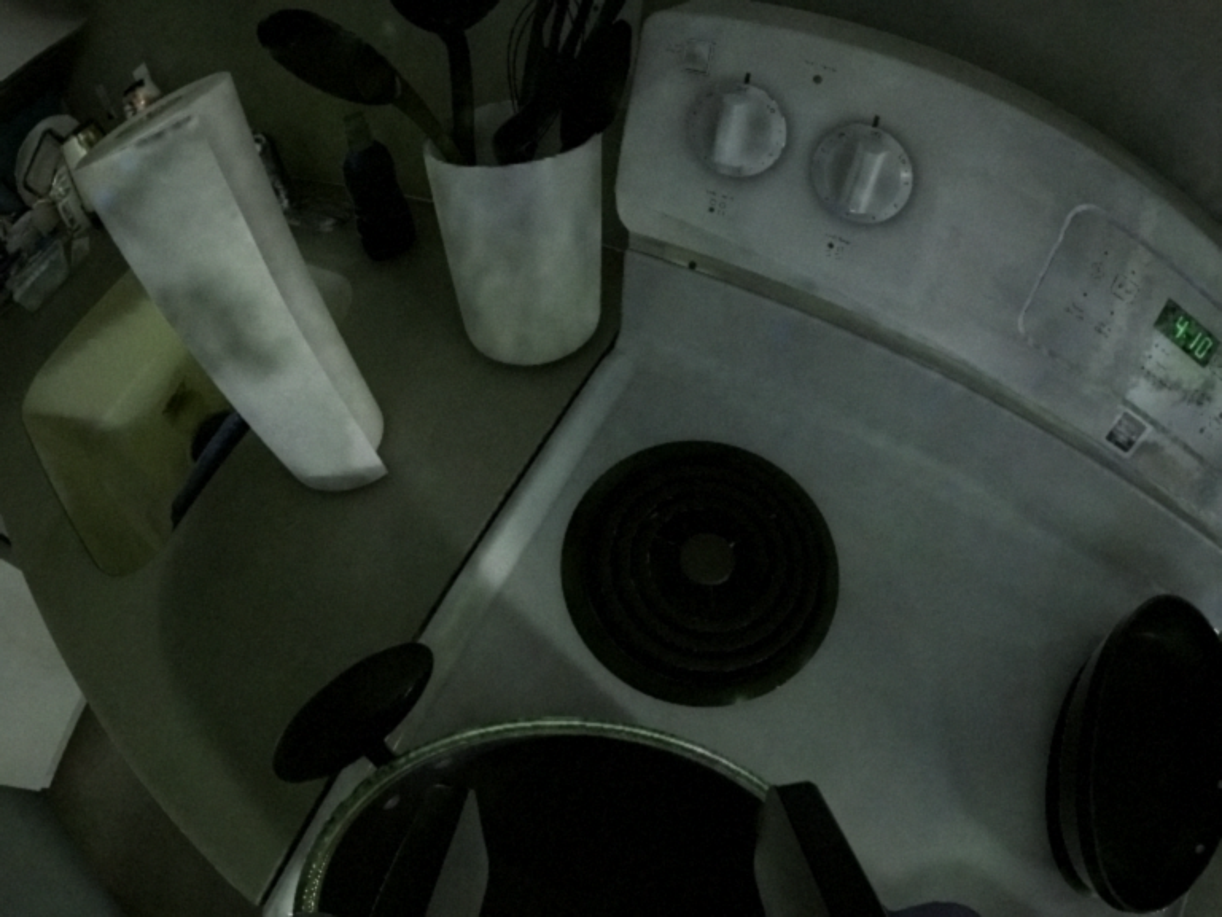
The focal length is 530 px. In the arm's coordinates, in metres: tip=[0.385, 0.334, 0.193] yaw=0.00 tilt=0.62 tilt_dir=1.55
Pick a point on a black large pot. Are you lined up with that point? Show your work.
Black large pot: pixel (360, 690)
Spot straight below the gripper: (612, 780)
Gap right in the picture: about -0.105 m
Gap up in the picture: about 0.029 m
Picture right, in the arm's axes = (cos(yaw), sin(yaw)) = (cos(0.00), sin(0.00)) = (1.000, 0.000)
Picture up, in the arm's axes = (-sin(yaw), cos(yaw)) = (0.000, 1.000)
Move = gap right * picture right + gap up * picture up = -0.105 * (1.000, 0.000) + 0.029 * (0.000, 1.000) = (-0.105, 0.029) m
New position = tip + move = (0.385, 0.334) + (-0.105, 0.029) = (0.280, 0.363) m
Length of the move = sqrt((-0.105)^2 + 0.029^2) = 0.109 m
Lined up (within 0.02 m)? 0.109 >= 0.02, so no
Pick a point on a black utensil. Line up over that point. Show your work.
Black utensil: pixel (309, 51)
Spot straight below the gripper: (612, 780)
Gap right in the picture: about -0.185 m
Gap up in the picture: about 0.340 m
Picture right, in the arm's axes = (cos(yaw), sin(yaw)) = (cos(0.00), sin(0.00)) = (1.000, 0.000)
Picture up, in the arm's axes = (-sin(yaw), cos(yaw)) = (0.000, 1.000)
Move = gap right * picture right + gap up * picture up = -0.185 * (1.000, 0.000) + 0.340 * (0.000, 1.000) = (-0.185, 0.340) m
New position = tip + move = (0.385, 0.334) + (-0.185, 0.340) = (0.200, 0.674) m
Length of the move = sqrt((-0.185)^2 + 0.340^2) = 0.387 m
Already lined up (within 0.02 m)? 0.387 >= 0.02, so no
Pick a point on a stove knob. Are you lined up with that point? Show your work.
Stove knob: pixel (748, 124)
Spot straight below the gripper: (612, 780)
Gap right in the picture: about 0.073 m
Gap up in the picture: about 0.287 m
Picture right, in the arm's axes = (cos(yaw), sin(yaw)) = (cos(0.00), sin(0.00)) = (1.000, 0.000)
Picture up, in the arm's axes = (-sin(yaw), cos(yaw)) = (0.000, 1.000)
Move = gap right * picture right + gap up * picture up = 0.073 * (1.000, 0.000) + 0.287 * (0.000, 1.000) = (0.073, 0.287) m
New position = tip + move = (0.385, 0.334) + (0.073, 0.287) = (0.458, 0.621) m
Length of the move = sqrt(0.073^2 + 0.287^2) = 0.296 m
Lined up (within 0.02 m)? 0.296 >= 0.02, so no
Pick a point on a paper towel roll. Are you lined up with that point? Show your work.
Paper towel roll: pixel (159, 188)
Spot straight below the gripper: (612, 780)
Gap right in the picture: about -0.186 m
Gap up in the picture: about 0.182 m
Picture right, in the arm's axes = (cos(yaw), sin(yaw)) = (cos(0.00), sin(0.00)) = (1.000, 0.000)
Picture up, in the arm's axes = (-sin(yaw), cos(yaw)) = (0.000, 1.000)
Move = gap right * picture right + gap up * picture up = -0.186 * (1.000, 0.000) + 0.182 * (0.000, 1.000) = (-0.186, 0.182) m
New position = tip + move = (0.385, 0.334) + (-0.186, 0.182) = (0.199, 0.516) m
Length of the move = sqrt((-0.186)^2 + 0.182^2) = 0.260 m
Lined up (within 0.02 m)? 0.260 >= 0.02, so no
